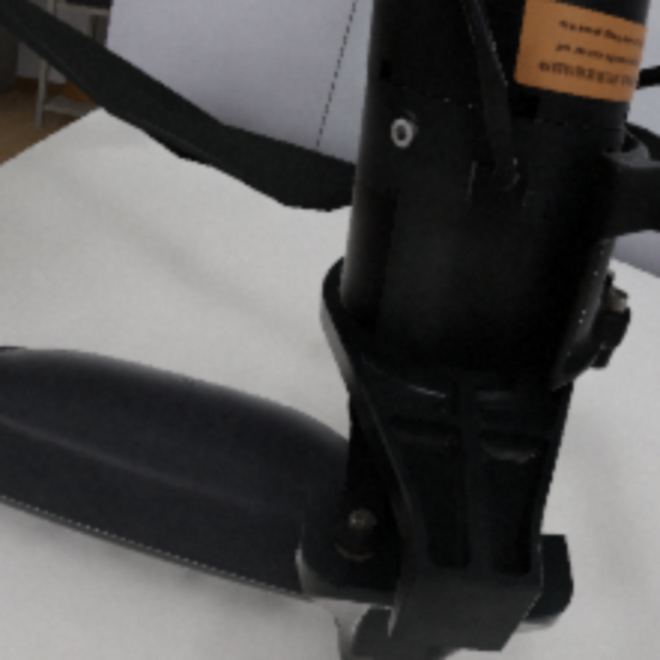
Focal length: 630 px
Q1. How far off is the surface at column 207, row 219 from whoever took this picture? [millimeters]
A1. 370

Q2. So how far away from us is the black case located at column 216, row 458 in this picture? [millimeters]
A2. 164

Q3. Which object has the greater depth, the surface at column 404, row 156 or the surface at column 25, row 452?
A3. surface at column 25, row 452

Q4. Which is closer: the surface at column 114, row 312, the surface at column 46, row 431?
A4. surface at column 46, row 431

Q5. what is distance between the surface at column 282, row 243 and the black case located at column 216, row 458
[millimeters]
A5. 223

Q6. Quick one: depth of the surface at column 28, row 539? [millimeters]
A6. 166

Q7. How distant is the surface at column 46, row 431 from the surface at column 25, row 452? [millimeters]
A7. 9

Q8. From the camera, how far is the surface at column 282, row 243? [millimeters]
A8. 370

